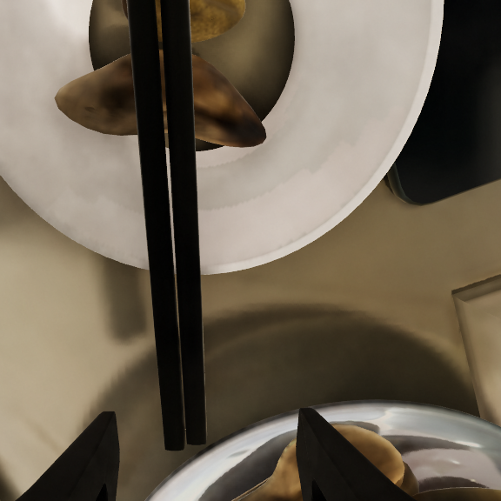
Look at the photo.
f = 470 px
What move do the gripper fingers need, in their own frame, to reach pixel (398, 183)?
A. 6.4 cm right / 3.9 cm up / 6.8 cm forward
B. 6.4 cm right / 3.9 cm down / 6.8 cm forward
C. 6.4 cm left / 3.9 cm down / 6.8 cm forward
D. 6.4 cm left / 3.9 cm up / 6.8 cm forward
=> A
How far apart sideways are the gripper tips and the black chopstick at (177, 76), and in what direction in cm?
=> 0.6 cm left.
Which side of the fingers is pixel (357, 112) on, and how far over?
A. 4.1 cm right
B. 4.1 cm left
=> A
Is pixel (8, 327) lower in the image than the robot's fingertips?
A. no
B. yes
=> A
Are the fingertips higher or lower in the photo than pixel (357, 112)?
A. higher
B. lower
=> B
